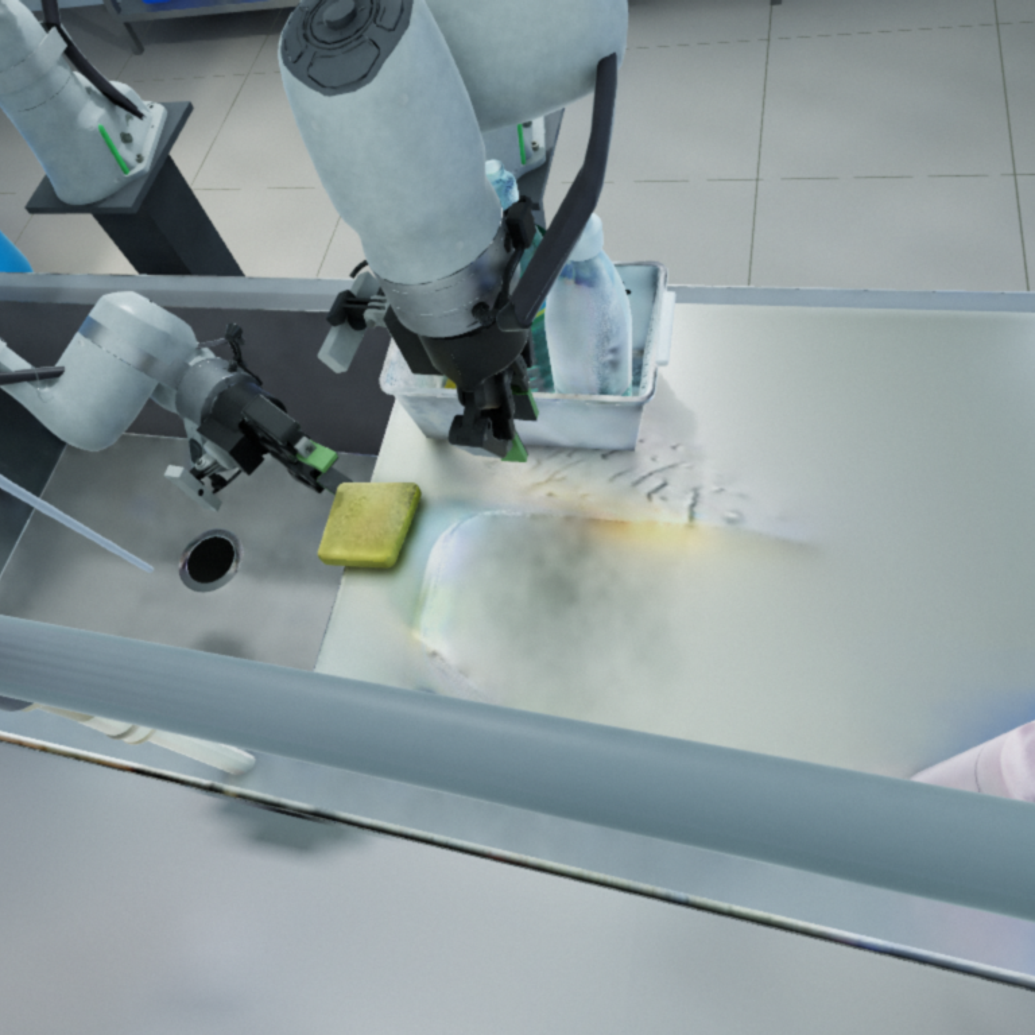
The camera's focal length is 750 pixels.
Width of the yellow sponge at pixel [384, 516] please.
1) 1.0 inches
2) 1.8 inches
3) 0.5 inches
4) 3.4 inches
4

Find the depth of the yellow sponge at pixel [384, 516].
1) 46.3 inches
2) 70.9 inches
3) 30.3 inches
3

